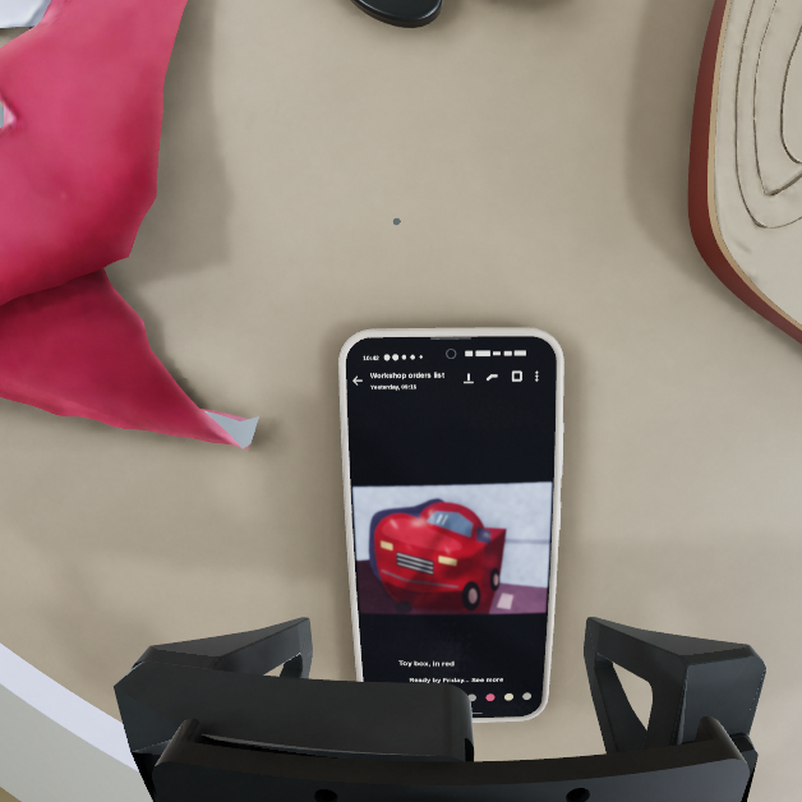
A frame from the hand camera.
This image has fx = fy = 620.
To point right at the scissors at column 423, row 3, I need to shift one centimetre to the left and twenty-two centimetres up.
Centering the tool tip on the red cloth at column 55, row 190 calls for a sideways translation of fourteen centimetres to the left.
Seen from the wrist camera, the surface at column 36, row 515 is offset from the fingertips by nineteen centimetres to the left.
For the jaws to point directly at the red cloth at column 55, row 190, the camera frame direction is up.
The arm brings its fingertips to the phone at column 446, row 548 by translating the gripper zero centimetres to the left, two centimetres up and four centimetres forward.
